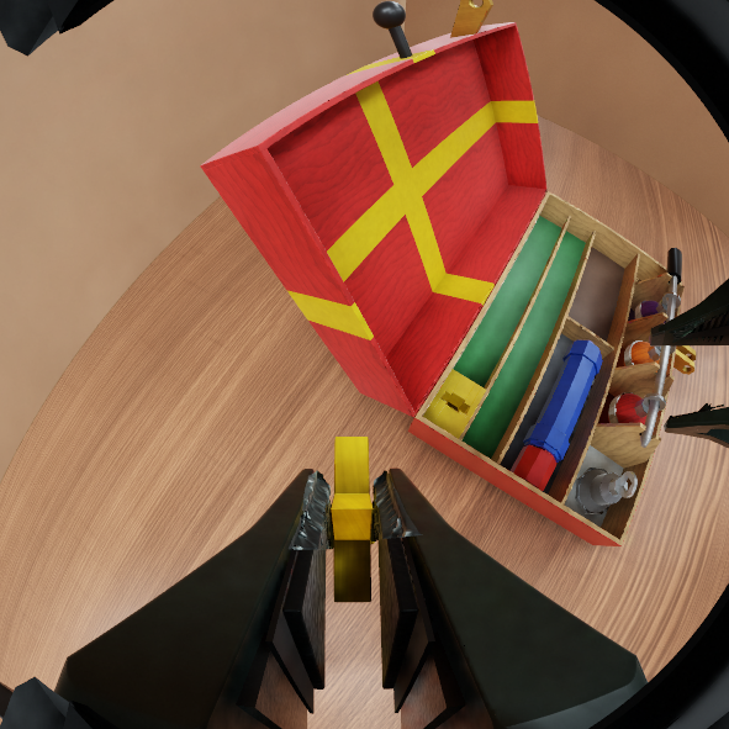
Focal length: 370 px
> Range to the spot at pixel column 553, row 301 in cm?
31.1 cm
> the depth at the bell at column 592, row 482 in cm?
23.1 cm
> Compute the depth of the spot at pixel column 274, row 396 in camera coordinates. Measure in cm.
28.5 cm
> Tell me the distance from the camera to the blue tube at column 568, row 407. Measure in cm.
24.0 cm
